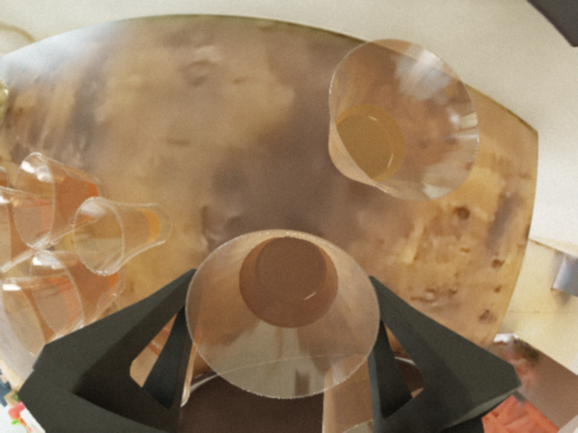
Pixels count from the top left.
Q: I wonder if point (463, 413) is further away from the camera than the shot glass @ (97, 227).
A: no
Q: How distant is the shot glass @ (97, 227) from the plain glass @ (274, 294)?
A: 12.0 cm
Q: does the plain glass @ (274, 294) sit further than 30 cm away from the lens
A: no
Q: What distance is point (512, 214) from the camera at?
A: 18.0 cm
